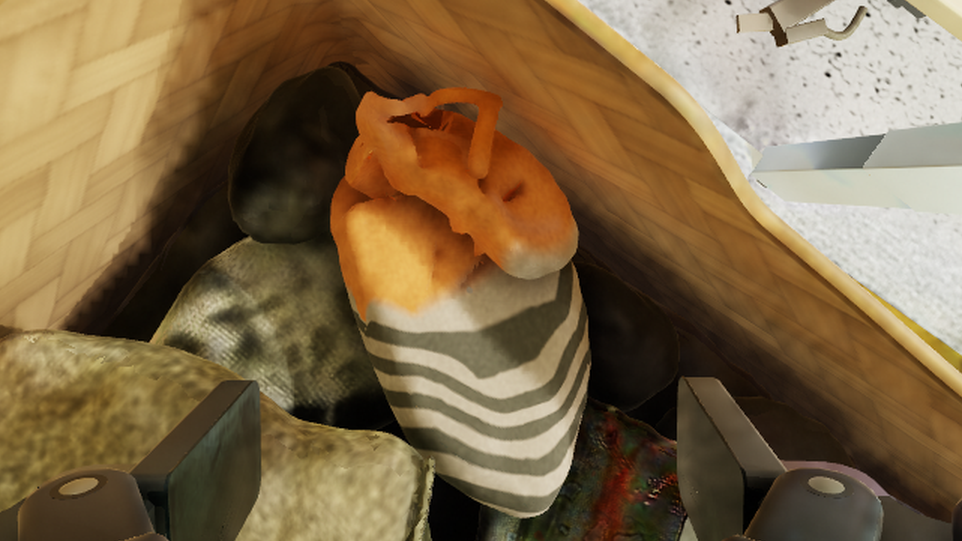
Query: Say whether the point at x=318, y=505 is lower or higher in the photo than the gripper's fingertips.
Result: lower
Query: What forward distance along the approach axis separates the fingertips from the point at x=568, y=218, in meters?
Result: about 0.051 m
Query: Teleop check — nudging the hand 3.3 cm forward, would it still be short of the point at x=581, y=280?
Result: yes
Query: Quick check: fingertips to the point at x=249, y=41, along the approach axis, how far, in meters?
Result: about 0.059 m
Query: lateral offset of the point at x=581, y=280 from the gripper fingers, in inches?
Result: 1.2 in to the right
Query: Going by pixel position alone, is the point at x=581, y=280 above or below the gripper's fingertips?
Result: above
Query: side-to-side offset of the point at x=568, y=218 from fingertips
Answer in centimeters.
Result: 2.3 cm to the right
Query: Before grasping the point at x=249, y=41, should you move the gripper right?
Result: no
